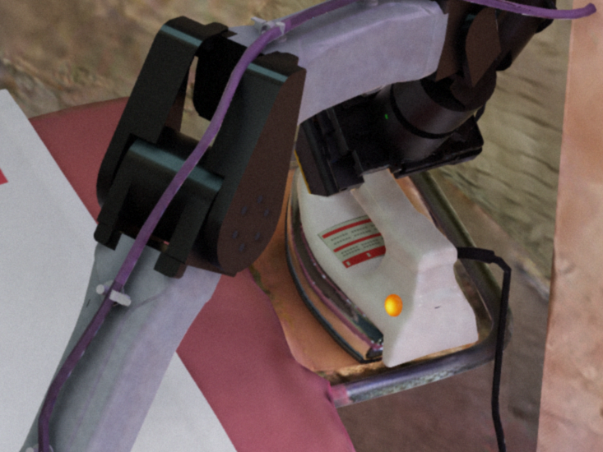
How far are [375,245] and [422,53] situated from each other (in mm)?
330

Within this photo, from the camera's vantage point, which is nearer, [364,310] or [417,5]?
[417,5]

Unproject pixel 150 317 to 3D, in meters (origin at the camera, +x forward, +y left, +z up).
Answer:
(1.410, 0.087, -0.053)

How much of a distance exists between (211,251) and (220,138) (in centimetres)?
6.5

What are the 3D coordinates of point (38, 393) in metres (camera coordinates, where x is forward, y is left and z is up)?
(1.759, 0.189, -0.120)

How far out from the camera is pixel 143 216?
1.422 m

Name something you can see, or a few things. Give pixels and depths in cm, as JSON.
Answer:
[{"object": "steam iron cable", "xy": [497, 425], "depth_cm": 187.7}, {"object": "white steam iron", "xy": [392, 284], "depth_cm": 179.4}]

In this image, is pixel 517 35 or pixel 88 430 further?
pixel 517 35

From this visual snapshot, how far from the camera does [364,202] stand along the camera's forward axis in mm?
1822

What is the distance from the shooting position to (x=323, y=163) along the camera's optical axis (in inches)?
68.54

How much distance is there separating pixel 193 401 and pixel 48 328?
13.1 centimetres

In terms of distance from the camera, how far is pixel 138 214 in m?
1.425

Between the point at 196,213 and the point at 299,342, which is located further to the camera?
the point at 299,342

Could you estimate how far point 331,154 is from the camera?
1.726m

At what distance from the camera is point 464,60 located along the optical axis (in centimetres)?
158.4

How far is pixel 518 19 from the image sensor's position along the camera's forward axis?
1658 millimetres

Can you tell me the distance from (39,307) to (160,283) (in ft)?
1.420

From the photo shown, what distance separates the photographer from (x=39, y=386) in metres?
1.764
